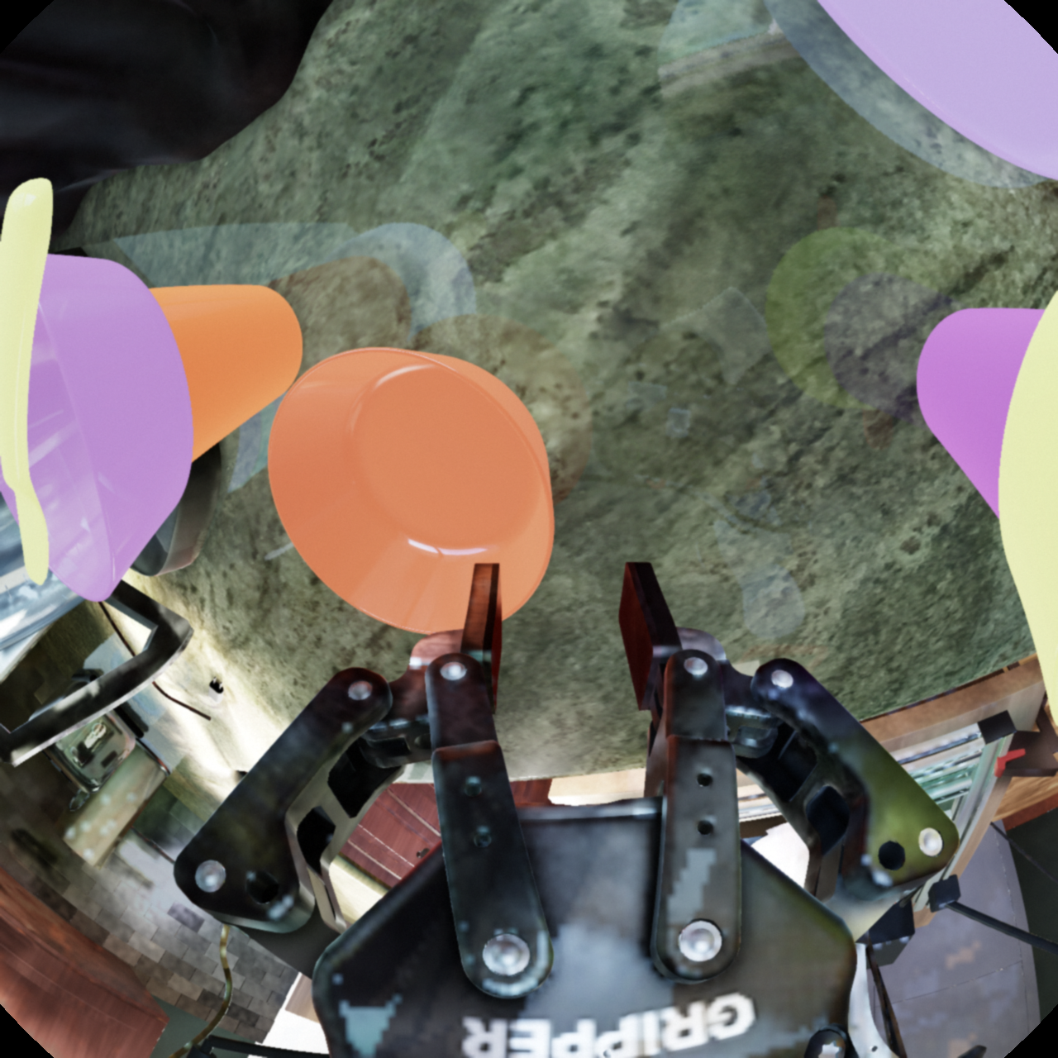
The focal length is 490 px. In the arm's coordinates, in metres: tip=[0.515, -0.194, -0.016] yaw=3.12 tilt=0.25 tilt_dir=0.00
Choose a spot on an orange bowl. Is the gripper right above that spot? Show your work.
Orange bowl: at (390, 540)
Going straight down, the gripper lands at: (595, 483)
Error right in the image ≈ -0.095 m
Error up in the image ≈ -0.036 m
Image right, in the arm's axes = (cos(yaw), sin(yaw)) = (cos(3.12), sin(3.12)) = (-1.000, 0.022)
Image up, in the arm's axes = (-sin(yaw), cos(yaw)) = (-0.022, -1.000)
Move = error right × image right + error up × image up = -0.095 × (-1.000, 0.022) + (-0.036) × (-0.022, -1.000) = (0.096, 0.034) m
Goal = tip + move = (0.515, -0.194) + (0.096, 0.034) = (0.611, -0.160) m
Length of the move = √(0.096² + 0.034²) = 0.102 m
Lined up (within 0.02 m)? 0.102 ≥ 0.02, so no
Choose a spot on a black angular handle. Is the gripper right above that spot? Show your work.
Black angular handle: at (173, 634)
Going straight down, the gripper lands at: (595, 483)
Error right in the image ≈ -0.248 m
Error up in the image ≈ -0.099 m
Image right, in the arm's axes = (cos(yaw), sin(yaw)) = (cos(3.12), sin(3.12)) = (-1.000, 0.022)
Image up, in the arm's axes = (-sin(yaw), cos(yaw)) = (-0.022, -1.000)
Move = error right × image right + error up × image up = -0.248 × (-1.000, 0.022) + (-0.099) × (-0.022, -1.000) = (0.250, 0.094) m
Goal = tip + move = (0.515, -0.194) + (0.250, 0.094) = (0.765, -0.100) m
Length of the move = √(0.250² + 0.094²) = 0.267 m
Lined up (within 0.02 m)? 0.267 ≥ 0.02, so no
